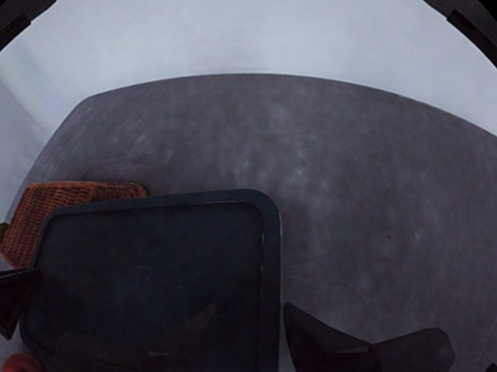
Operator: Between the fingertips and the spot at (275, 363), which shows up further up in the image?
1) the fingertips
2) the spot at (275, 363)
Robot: 1
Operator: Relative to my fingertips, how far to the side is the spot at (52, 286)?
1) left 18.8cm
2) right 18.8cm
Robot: 1
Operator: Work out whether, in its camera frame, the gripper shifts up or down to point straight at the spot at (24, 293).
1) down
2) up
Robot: 1
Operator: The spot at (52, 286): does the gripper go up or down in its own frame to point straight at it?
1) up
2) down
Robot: 2
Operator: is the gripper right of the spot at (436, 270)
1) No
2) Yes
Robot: 1
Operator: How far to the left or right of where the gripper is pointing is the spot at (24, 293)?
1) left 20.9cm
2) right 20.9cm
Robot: 1
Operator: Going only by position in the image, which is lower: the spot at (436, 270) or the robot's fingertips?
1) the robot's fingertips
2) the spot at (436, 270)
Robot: 1
